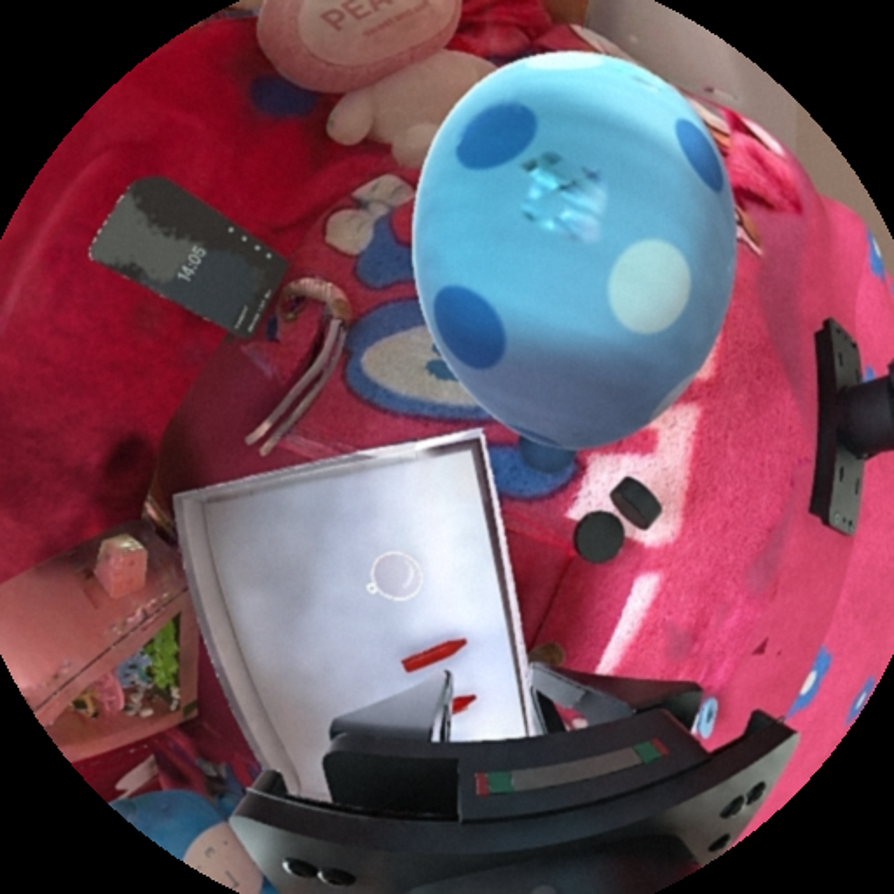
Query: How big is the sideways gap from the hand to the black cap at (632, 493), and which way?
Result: 81 millimetres to the right
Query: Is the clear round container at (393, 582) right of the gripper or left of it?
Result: left
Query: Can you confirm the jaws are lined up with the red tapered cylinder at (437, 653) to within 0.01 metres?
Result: no
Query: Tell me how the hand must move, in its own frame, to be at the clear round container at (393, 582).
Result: 49 millimetres to the left; 26 millimetres up; 69 millimetres forward
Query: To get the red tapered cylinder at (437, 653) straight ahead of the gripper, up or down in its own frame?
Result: down
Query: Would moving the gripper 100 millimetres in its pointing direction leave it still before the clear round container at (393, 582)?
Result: no
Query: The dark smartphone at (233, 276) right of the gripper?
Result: no
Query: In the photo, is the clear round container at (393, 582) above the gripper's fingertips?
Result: yes
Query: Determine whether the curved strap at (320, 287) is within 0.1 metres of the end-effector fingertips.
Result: no
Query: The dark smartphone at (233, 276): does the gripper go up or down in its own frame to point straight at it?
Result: up
